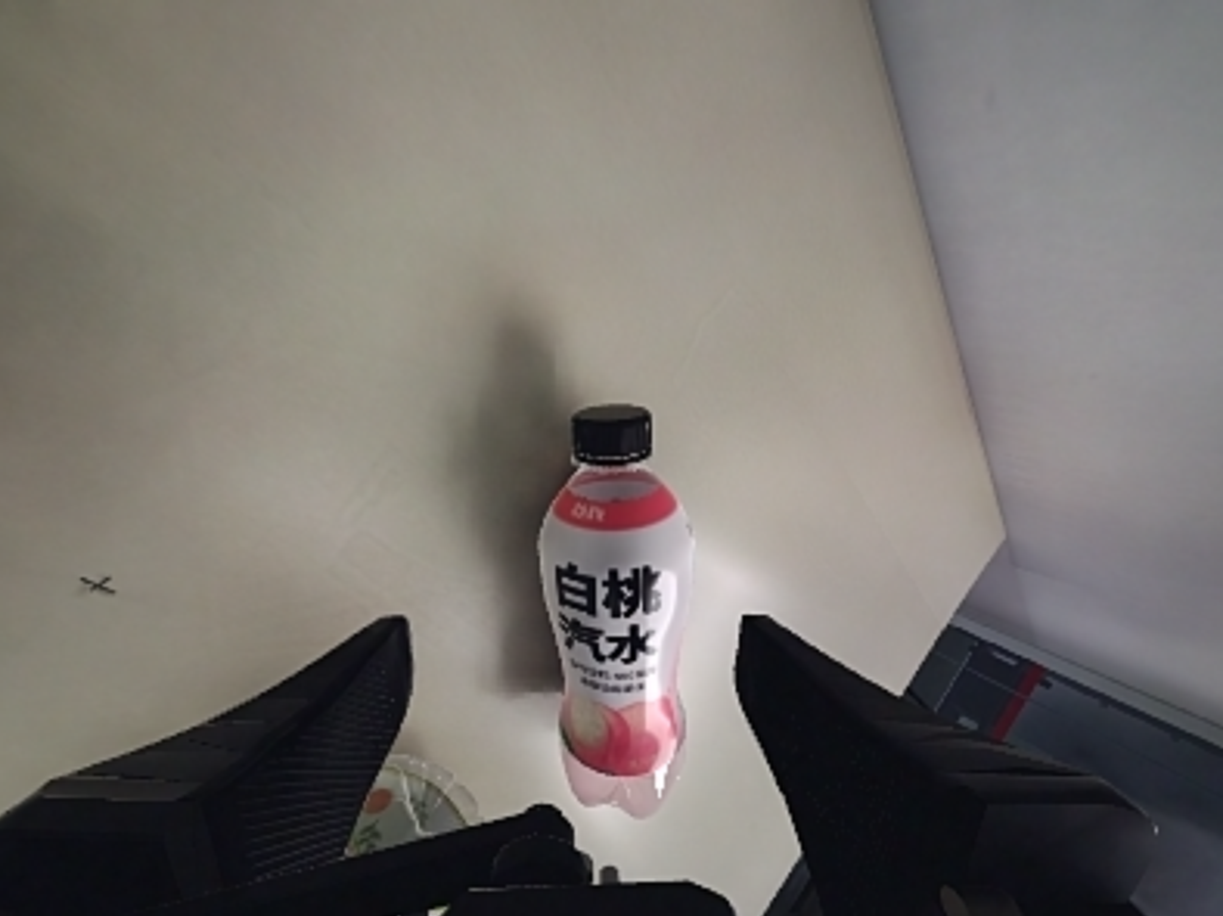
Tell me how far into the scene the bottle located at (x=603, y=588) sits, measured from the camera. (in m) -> The depth is 0.179 meters.
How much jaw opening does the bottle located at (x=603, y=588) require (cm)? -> It's about 5.4 centimeters across.
